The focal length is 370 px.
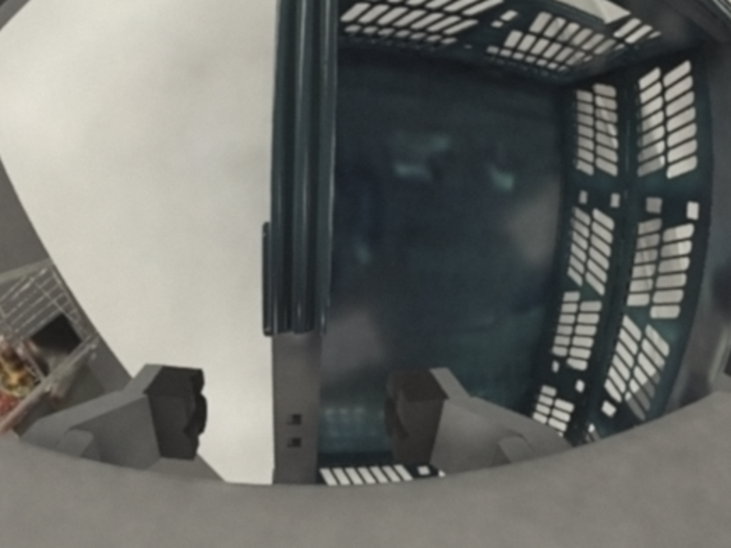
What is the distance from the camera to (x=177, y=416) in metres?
0.07

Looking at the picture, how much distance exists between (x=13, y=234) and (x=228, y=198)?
3.846 feet

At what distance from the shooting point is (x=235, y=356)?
0.24 m

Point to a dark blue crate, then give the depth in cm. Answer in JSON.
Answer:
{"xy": [431, 201], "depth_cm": 22.9}

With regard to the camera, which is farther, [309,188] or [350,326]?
[350,326]

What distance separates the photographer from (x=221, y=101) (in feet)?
0.65

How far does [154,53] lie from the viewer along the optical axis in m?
0.18

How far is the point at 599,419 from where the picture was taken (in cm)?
19.5

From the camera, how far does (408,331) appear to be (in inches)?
9.75

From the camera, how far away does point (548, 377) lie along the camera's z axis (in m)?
0.25

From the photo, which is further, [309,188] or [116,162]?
[116,162]

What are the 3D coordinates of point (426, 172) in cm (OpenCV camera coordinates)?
(3.9, -6.2, 22.4)

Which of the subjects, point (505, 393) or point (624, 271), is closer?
point (624, 271)

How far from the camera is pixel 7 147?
0.17 metres

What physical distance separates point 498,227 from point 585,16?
0.15 m

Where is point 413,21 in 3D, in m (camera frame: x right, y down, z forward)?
(0.029, -0.124, 0.156)

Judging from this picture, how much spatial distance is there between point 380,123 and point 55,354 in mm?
990

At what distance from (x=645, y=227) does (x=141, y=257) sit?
400mm
